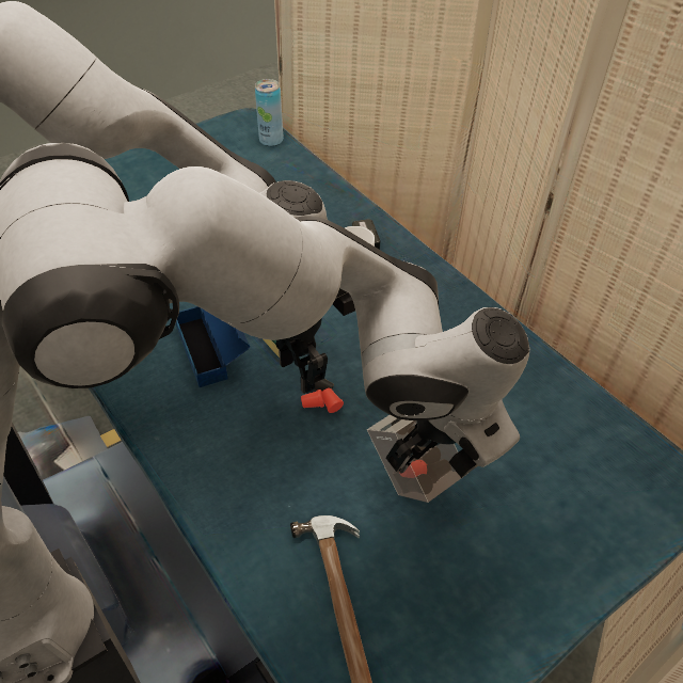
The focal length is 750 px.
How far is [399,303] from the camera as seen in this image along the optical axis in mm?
827

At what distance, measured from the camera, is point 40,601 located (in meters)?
0.875

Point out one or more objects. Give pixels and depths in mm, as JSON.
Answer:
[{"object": "light blue drink can", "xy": [268, 136], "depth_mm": 1731}, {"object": "hammer", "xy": [350, 635], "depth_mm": 967}]

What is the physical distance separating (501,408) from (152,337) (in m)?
0.502

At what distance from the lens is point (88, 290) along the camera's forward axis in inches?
19.75

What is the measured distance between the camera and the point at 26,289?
50.3 centimetres

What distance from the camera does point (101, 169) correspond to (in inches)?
23.90

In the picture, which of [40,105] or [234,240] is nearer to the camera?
[234,240]

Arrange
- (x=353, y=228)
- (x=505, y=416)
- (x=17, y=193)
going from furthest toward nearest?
(x=353, y=228), (x=505, y=416), (x=17, y=193)

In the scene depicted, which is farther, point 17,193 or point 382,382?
point 382,382

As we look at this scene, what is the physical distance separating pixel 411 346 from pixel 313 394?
1.484ft

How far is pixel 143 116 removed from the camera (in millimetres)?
891

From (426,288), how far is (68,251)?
1.441 ft

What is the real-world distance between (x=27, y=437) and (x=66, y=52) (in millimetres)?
1495

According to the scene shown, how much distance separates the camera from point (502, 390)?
2.685ft

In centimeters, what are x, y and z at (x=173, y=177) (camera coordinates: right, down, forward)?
(-13.0, -12.7, 57.7)

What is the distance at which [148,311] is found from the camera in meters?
0.530

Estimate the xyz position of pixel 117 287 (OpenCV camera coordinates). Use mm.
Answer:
(-154, -37, 514)
